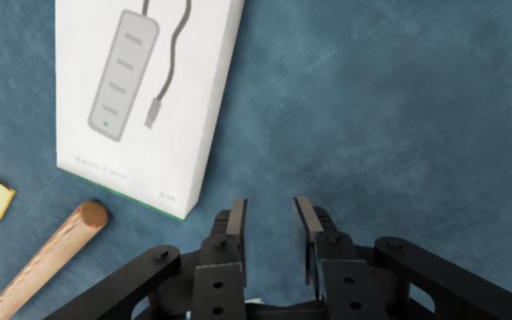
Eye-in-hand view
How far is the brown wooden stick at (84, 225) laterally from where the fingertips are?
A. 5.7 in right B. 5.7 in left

B

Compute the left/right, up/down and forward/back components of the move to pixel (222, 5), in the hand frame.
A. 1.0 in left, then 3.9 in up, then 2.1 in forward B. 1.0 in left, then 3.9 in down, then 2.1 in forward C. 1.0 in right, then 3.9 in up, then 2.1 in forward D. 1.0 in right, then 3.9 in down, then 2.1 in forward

A

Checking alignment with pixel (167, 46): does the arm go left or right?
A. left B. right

A

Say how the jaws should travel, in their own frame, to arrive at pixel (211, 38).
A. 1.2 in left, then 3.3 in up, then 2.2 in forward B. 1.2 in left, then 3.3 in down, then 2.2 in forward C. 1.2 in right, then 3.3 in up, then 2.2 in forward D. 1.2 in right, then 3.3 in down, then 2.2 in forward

A

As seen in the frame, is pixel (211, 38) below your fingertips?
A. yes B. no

B

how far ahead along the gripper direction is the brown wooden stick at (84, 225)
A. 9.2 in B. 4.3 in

B

